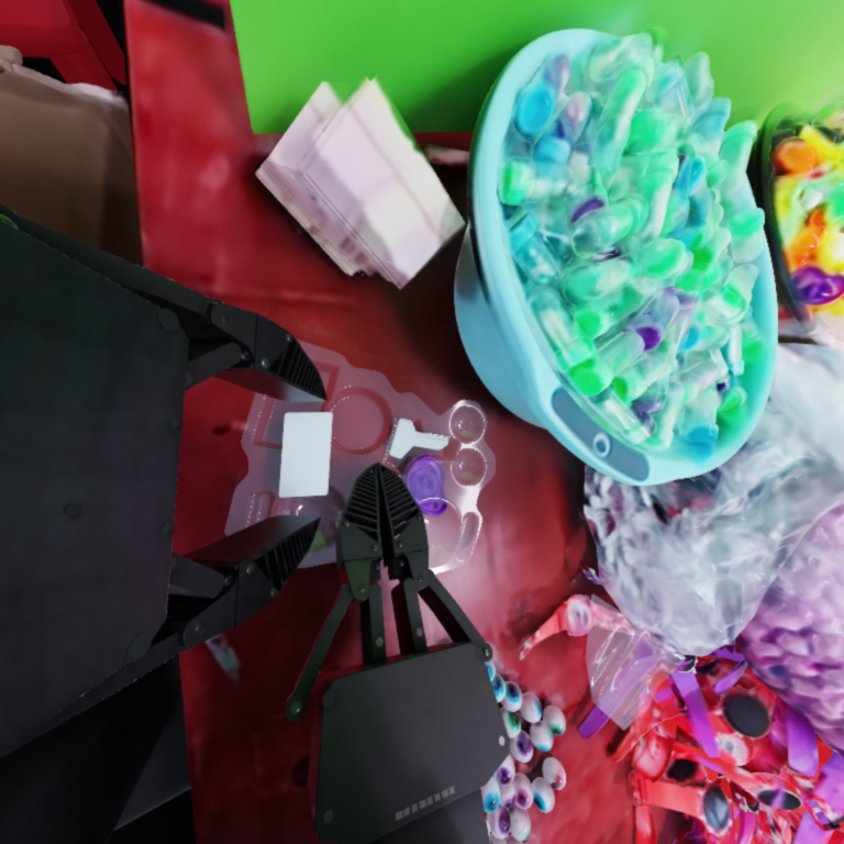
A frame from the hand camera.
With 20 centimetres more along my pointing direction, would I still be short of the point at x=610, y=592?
No.
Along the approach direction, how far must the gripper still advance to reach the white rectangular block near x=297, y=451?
0.8 centimetres.
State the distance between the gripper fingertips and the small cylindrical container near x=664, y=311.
23.4 centimetres.
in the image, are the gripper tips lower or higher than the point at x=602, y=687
Higher.
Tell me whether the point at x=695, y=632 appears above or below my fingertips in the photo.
Below.
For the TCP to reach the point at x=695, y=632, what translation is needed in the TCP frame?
Right by 26.9 centimetres, down by 13.9 centimetres, forward by 10.8 centimetres.
